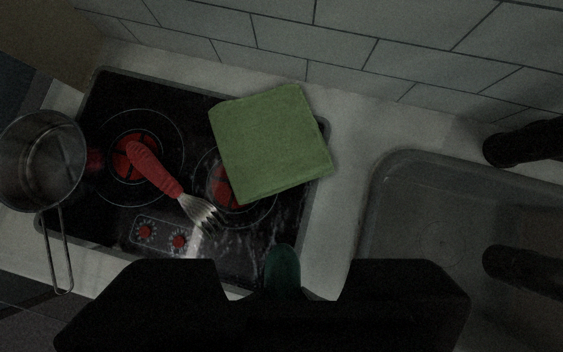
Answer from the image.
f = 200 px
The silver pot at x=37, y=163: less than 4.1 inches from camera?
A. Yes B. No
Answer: B. No
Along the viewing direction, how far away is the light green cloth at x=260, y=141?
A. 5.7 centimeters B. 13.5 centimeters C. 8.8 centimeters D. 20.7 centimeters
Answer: D. 20.7 centimeters
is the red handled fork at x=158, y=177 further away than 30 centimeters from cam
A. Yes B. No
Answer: B. No
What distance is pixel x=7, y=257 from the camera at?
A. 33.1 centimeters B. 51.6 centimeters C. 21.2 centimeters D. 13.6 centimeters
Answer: C. 21.2 centimeters
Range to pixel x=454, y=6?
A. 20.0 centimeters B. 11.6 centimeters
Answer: B. 11.6 centimeters
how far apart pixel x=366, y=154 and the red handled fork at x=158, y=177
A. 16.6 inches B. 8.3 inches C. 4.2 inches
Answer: B. 8.3 inches
